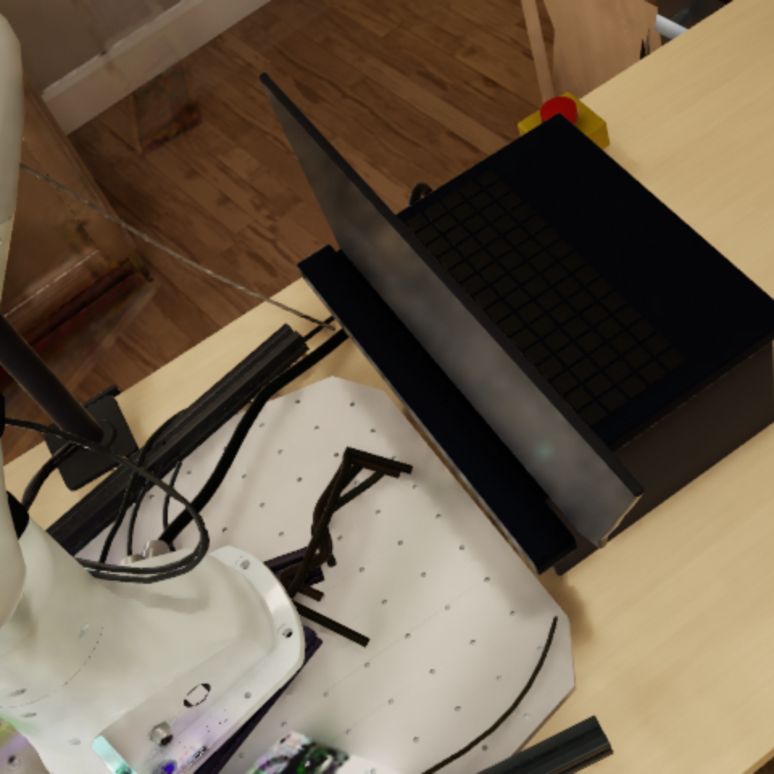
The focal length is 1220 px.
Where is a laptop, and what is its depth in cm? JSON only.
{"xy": [632, 312], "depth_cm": 97.1}
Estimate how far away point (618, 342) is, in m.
0.96
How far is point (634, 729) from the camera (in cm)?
94.1
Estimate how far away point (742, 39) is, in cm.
136.3
